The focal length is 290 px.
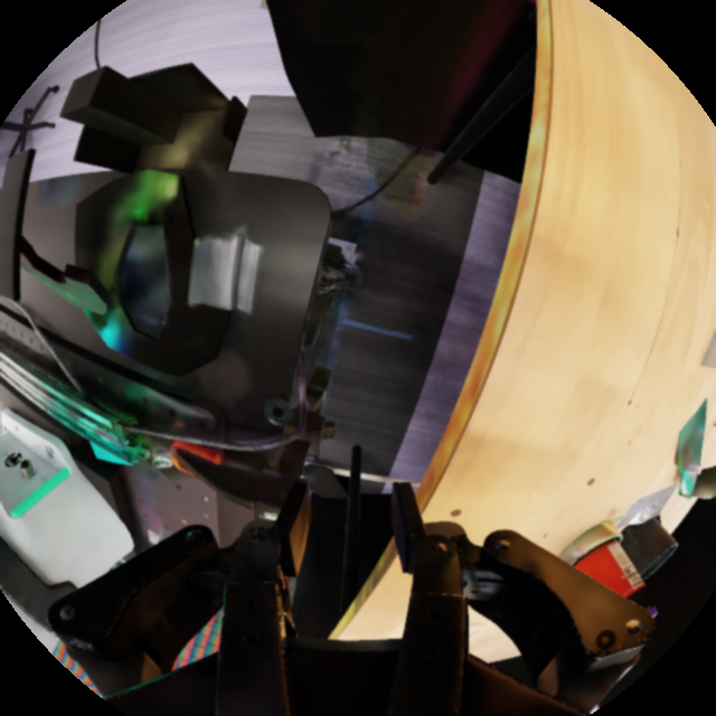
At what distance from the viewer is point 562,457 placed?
0.570ft

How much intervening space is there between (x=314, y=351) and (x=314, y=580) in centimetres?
80.9

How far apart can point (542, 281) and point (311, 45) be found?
600mm

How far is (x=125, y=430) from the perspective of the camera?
153 mm

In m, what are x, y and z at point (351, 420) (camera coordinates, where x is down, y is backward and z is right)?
(0.245, -1.143, -0.024)

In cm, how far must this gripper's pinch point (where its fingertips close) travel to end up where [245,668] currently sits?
9.2

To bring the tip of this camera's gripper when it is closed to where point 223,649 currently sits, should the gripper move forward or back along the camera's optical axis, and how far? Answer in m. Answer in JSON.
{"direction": "back", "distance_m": 0.087}

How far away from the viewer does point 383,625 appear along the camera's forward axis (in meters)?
0.269

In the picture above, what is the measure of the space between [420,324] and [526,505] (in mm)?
863

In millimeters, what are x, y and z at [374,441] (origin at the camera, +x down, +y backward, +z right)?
(343, -1173, 67)

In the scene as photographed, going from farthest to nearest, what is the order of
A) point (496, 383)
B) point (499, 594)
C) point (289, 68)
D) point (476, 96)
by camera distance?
point (476, 96) → point (289, 68) → point (496, 383) → point (499, 594)

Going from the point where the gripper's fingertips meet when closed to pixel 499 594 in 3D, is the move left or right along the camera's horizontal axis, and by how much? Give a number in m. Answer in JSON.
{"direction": "right", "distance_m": 0.045}

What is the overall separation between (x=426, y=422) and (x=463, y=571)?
112.3 centimetres

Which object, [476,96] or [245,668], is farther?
[476,96]

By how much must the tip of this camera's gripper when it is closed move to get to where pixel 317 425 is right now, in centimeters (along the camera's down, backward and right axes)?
(-0.2, -13.3, -3.3)

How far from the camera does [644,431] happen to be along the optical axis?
168mm

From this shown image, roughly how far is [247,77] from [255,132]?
11.47 inches

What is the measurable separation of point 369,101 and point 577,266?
0.745m

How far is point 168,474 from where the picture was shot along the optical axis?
0.630 feet

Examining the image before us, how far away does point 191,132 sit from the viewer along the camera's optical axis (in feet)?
0.412

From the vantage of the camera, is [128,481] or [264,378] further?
[128,481]

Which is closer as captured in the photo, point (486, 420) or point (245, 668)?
point (245, 668)

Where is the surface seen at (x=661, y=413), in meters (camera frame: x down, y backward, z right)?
(0.051, -0.163, 0.280)

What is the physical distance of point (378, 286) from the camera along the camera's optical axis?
0.978 m

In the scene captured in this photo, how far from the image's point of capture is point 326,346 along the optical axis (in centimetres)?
104.9

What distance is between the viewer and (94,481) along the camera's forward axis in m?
0.164

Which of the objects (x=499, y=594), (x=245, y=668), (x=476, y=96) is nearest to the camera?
(x=245, y=668)
